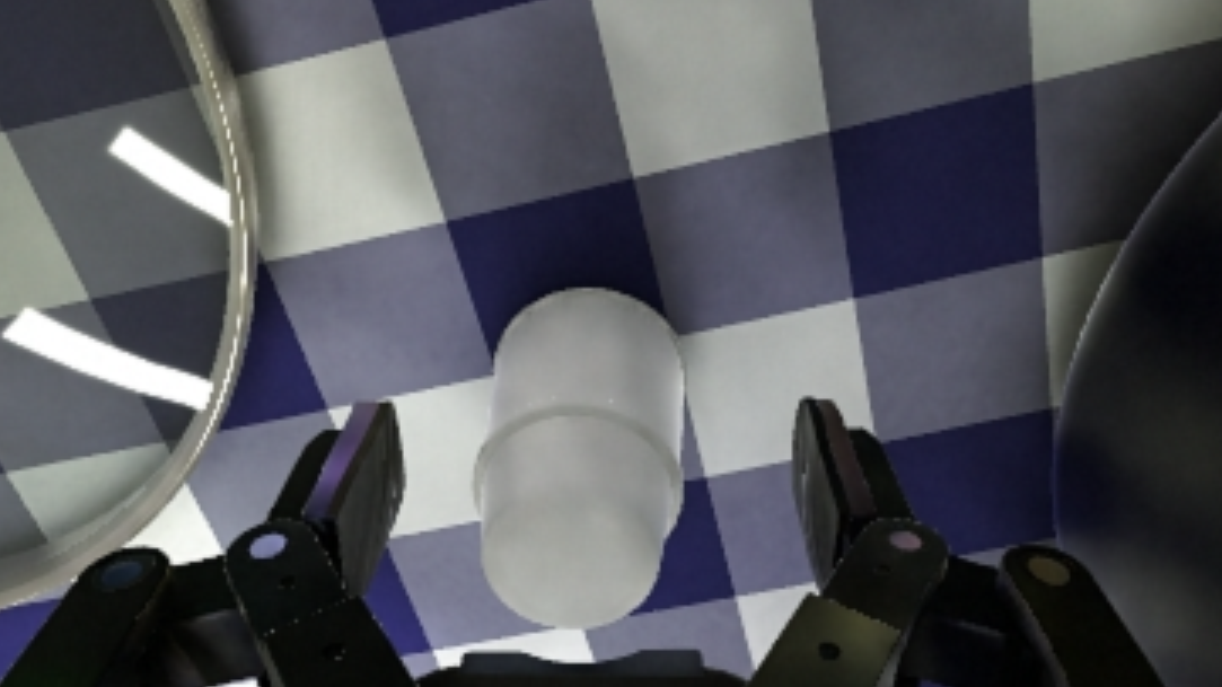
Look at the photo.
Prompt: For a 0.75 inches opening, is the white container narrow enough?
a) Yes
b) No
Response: b

